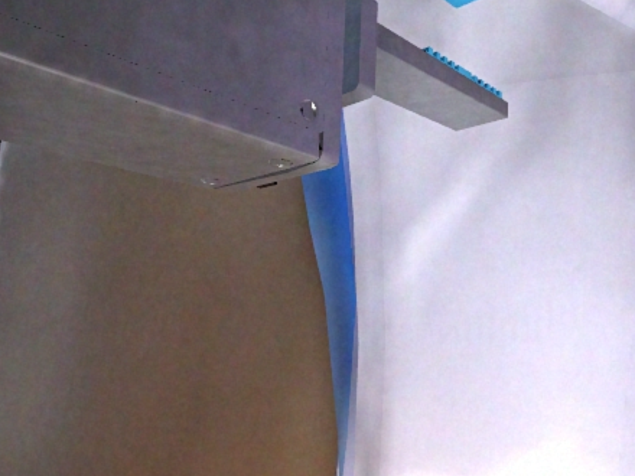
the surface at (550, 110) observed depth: 24.6 centimeters
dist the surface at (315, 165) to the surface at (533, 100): 15.5 centimeters
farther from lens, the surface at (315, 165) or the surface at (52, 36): the surface at (315, 165)
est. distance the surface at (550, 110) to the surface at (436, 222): 6.7 centimeters
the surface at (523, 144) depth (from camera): 24.8 centimeters
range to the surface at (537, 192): 24.3 centimeters
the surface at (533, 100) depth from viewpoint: 24.9 centimeters
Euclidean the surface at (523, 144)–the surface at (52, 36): 20.2 centimeters
